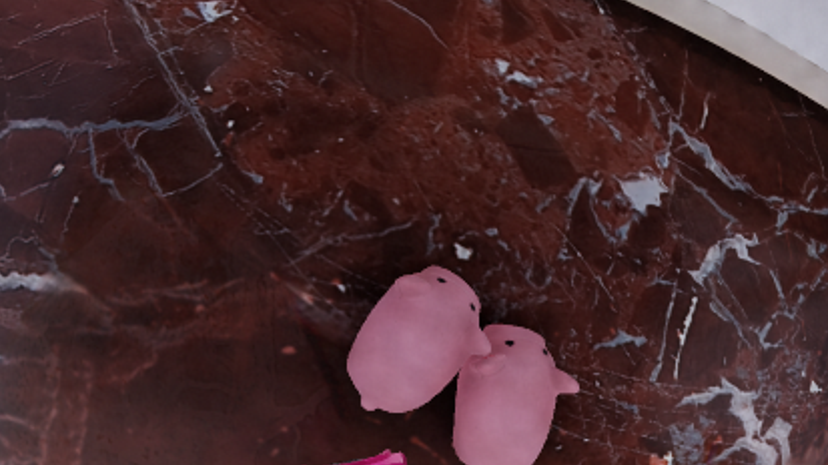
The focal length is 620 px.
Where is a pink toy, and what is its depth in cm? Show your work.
Location: (411, 335)
Opposite edges: (354, 386), (472, 292)
Size in pixels = √((472 − 354)² + (386 − 292)²) = 151 px
Real size ≈ 4.4 cm
Depth = focal length × real size / size in pixels = 620 × 4.4 / 151 = 18.1 cm
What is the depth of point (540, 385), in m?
0.167
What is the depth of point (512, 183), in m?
0.205
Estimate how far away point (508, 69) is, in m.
0.214
